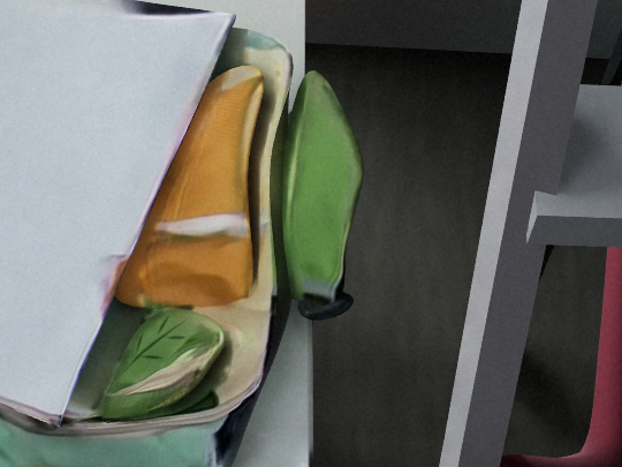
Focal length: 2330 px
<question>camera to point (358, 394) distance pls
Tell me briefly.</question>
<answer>Its depth is about 2.27 metres.</answer>
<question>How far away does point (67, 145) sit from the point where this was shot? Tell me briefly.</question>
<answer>Roughly 1.48 metres.</answer>
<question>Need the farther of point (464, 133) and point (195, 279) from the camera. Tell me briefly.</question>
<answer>Point (464, 133) is the farther one.</answer>
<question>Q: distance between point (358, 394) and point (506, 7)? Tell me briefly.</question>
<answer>Straight line: 0.45 metres.</answer>
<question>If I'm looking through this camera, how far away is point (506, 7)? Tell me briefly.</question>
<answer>Estimated at 2.42 metres.</answer>
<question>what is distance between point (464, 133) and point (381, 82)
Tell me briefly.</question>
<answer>Somewhere around 0.10 metres.</answer>
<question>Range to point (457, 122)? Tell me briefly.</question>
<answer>Approximately 2.44 metres.</answer>
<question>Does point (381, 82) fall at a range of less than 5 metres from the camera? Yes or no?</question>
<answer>yes</answer>
